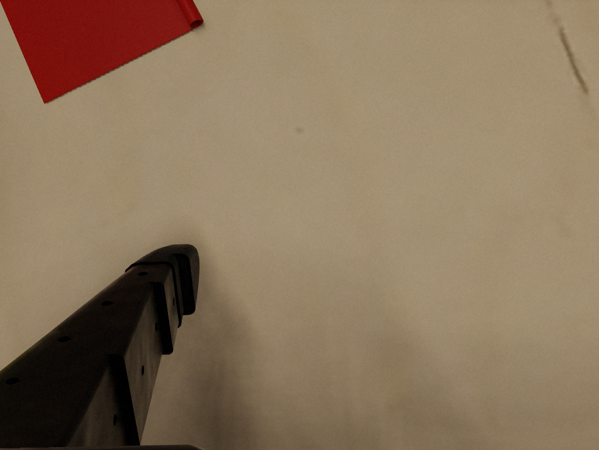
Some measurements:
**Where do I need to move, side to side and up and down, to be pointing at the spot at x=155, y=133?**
Left 2.9 centimetres, up 0.7 centimetres.

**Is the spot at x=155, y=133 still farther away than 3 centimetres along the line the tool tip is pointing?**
Yes.

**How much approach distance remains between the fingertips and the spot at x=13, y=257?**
3.4 centimetres.

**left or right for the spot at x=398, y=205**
Right.

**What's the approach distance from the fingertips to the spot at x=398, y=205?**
3.0 centimetres.

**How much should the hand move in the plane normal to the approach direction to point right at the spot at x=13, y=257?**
Left 6.4 centimetres, down 2.0 centimetres.

